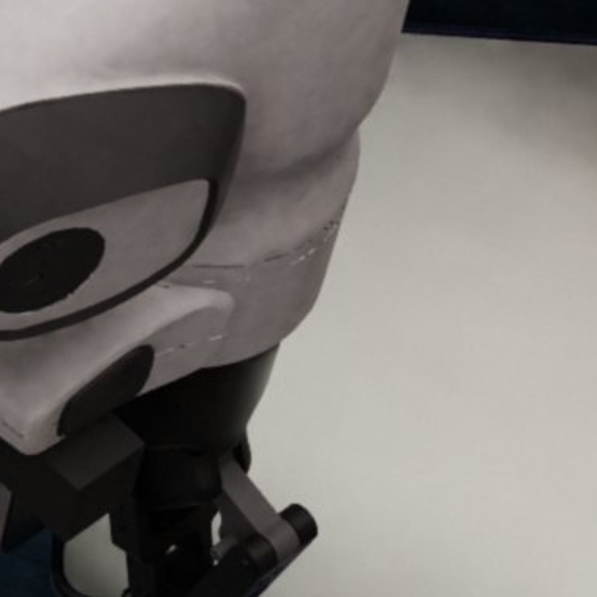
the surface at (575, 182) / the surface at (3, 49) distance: 1.4 ft.
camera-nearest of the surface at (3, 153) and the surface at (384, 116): The surface at (3, 153).
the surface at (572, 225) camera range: 4.8 ft.
